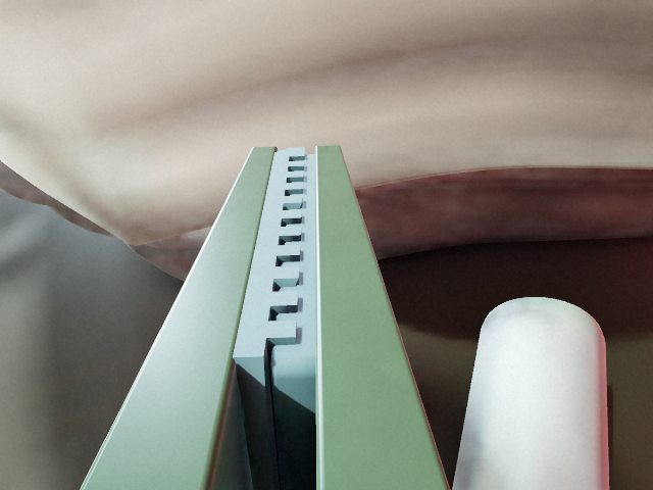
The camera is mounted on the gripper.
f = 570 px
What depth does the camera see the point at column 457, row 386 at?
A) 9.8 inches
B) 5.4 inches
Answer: A
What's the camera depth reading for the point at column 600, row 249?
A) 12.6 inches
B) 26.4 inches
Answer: A
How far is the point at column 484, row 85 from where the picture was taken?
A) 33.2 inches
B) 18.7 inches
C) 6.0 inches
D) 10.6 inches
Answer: C
